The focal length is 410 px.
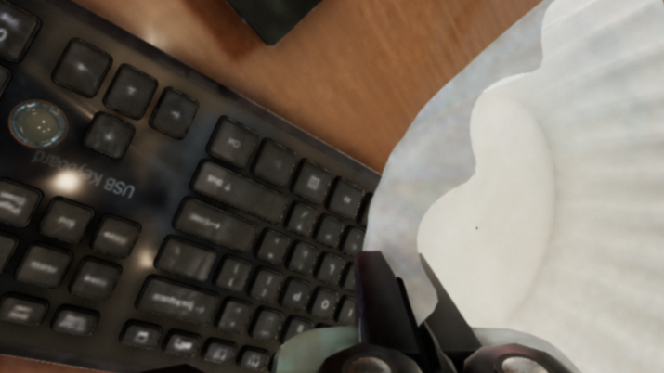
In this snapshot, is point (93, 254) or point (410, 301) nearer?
point (410, 301)

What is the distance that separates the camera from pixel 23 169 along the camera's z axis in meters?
0.157

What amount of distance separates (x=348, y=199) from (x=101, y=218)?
122mm

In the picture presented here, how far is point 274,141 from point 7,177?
110 mm

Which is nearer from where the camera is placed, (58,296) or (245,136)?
(58,296)

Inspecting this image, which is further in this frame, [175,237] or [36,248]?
[175,237]

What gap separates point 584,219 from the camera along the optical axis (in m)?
0.156

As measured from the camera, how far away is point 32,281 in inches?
6.22

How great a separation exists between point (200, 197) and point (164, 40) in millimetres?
75

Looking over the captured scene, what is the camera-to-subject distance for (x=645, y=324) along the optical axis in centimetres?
14.5

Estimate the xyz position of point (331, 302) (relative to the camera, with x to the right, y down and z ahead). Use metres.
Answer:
(-0.001, 0.065, 0.229)

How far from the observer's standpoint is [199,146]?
19.0 centimetres

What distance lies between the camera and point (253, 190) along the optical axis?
20.2cm

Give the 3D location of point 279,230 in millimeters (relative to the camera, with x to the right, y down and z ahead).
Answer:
(-28, 23, 214)

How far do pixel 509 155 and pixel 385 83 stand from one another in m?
0.130

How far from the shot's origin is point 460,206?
5.10 inches

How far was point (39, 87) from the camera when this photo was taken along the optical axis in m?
0.158
